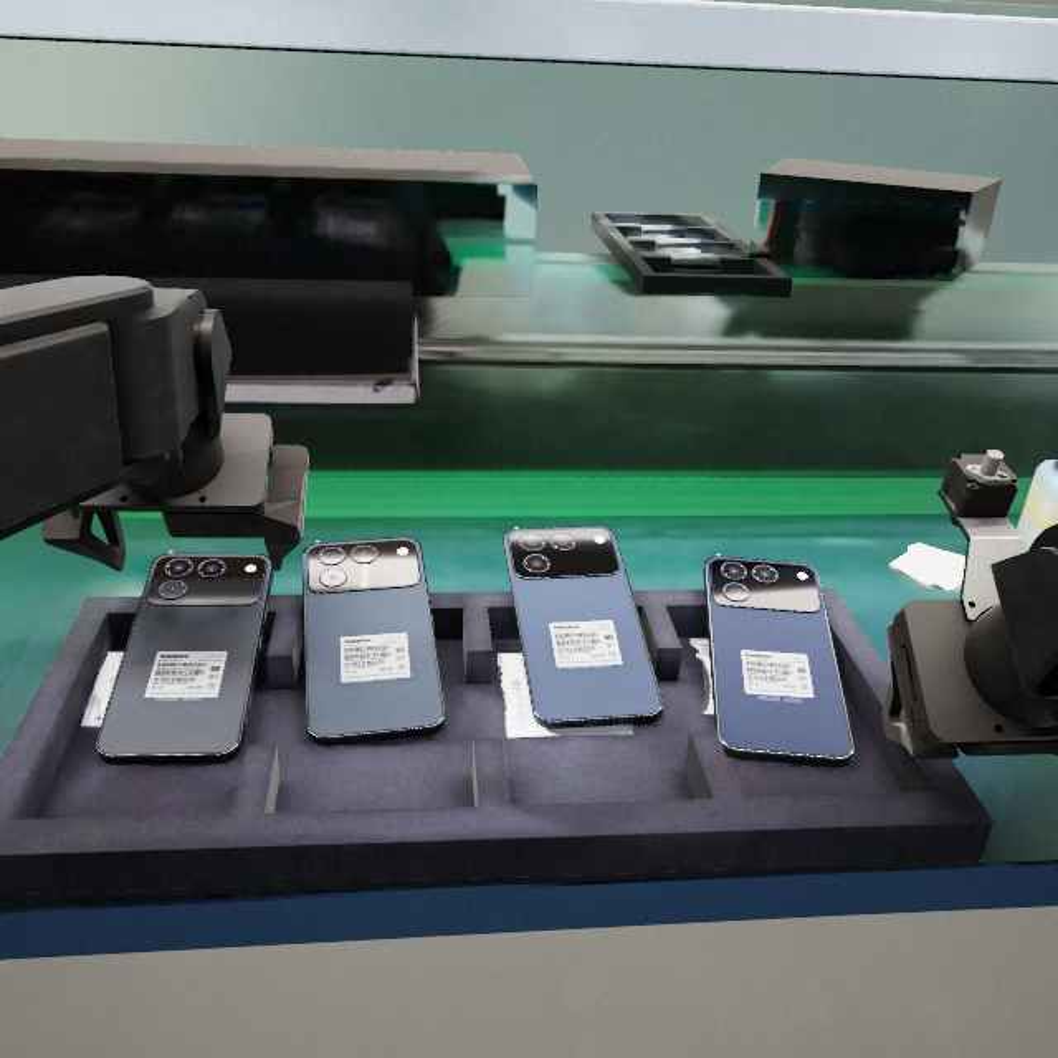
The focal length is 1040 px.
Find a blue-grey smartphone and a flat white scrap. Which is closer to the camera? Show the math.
Blue-grey smartphone: pixel (605, 642), depth ≈ 63.3 cm
Flat white scrap: pixel (951, 571), depth ≈ 78.7 cm
Comparison: 63.3 < 78.7
Closer: blue-grey smartphone
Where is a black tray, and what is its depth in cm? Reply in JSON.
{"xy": [772, 278], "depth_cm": 150.4}
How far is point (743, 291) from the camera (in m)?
1.508
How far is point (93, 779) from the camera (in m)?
0.540
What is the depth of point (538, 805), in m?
0.502
